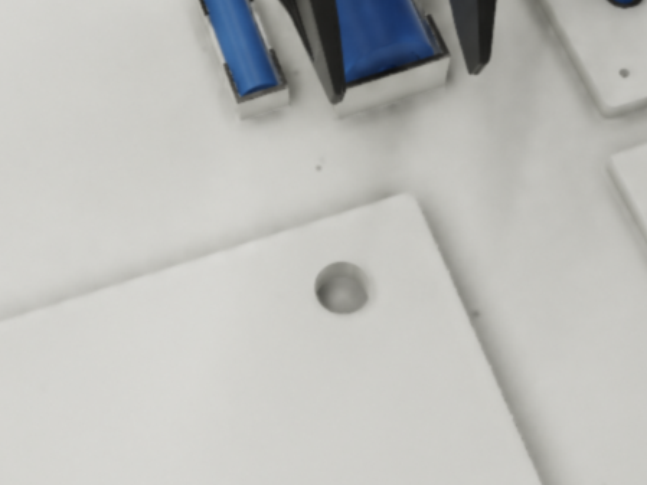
Camera-to-thin blue rod near (x=245, y=56) range?
Answer: 0.356 metres.
How far is the surface at (x=215, y=28) from me, looking through this camera?
Answer: It's 0.365 metres away.
How far is the surface at (x=441, y=124) from me, looking through this camera?
Answer: Depth: 0.363 metres.
Report the depth value at the surface at (x=559, y=478).
Answer: Around 0.319 metres.
which is nearer, the surface at (x=482, y=451) or the surface at (x=164, y=124)
Answer: The surface at (x=482, y=451) is closer.
How far into the scene is the surface at (x=509, y=87), counting from the camera?
Answer: It's 0.369 metres away.
